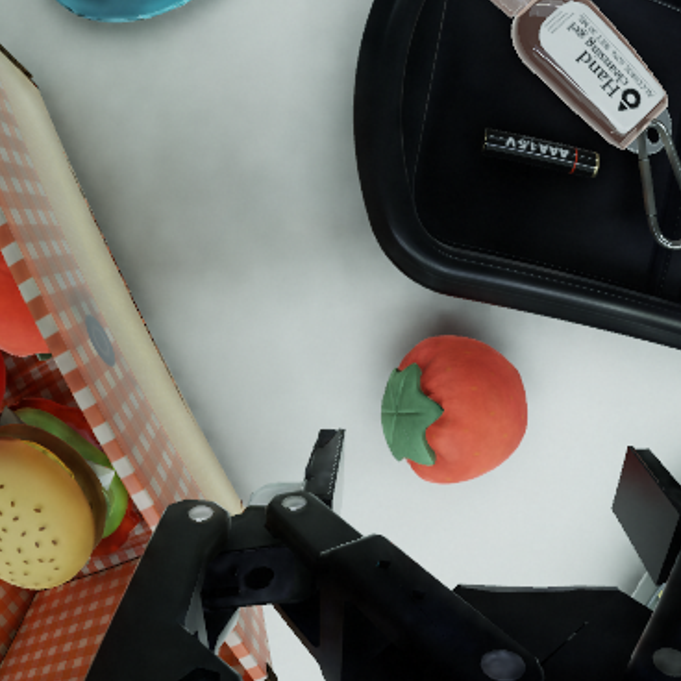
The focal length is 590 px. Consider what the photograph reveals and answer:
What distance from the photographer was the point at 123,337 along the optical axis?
0.634ft

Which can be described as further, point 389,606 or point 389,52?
point 389,52

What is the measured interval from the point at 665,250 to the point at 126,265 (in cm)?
21.9

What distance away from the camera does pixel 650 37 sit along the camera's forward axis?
0.193 meters

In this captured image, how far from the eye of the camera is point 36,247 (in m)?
0.146

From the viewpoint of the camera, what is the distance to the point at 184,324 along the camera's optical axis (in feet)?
0.785

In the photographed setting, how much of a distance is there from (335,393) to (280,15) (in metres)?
0.154

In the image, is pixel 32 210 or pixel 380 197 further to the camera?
pixel 380 197

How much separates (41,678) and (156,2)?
0.286 meters

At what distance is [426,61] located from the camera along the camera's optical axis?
0.184 m

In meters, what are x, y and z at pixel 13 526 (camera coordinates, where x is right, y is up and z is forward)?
(-0.119, -0.063, 0.183)

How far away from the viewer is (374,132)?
186mm

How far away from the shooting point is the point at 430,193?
0.713ft

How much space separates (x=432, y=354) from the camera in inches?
8.00

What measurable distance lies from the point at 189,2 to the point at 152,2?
0.015 metres

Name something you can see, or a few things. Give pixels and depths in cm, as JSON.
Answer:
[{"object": "red toy fruit", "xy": [432, 398], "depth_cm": 19.4}, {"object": "hand sanitizer bottle", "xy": [561, 17], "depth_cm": 17.8}]

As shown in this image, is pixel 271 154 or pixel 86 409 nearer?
pixel 86 409

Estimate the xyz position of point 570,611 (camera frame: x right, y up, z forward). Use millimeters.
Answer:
(39, -44, 86)
